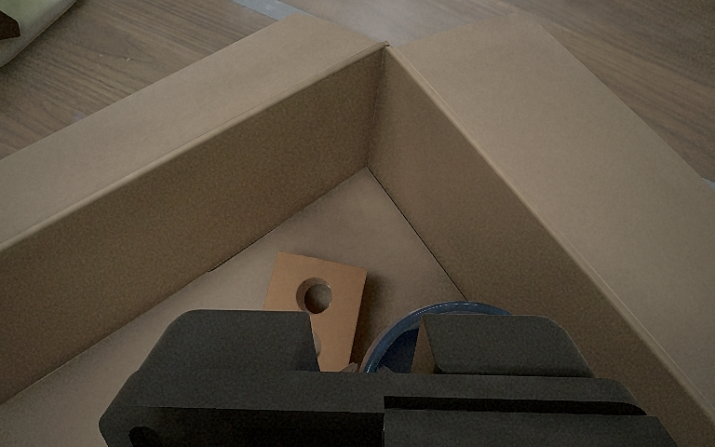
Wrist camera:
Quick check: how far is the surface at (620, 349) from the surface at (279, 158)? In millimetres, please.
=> 162 millimetres.
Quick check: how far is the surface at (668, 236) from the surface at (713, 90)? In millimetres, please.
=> 259 millimetres.
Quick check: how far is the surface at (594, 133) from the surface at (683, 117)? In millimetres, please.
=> 212 millimetres.
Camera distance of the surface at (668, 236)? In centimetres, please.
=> 14.7 centimetres.
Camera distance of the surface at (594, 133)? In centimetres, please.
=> 16.4 centimetres.
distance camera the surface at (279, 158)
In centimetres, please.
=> 18.0 centimetres.
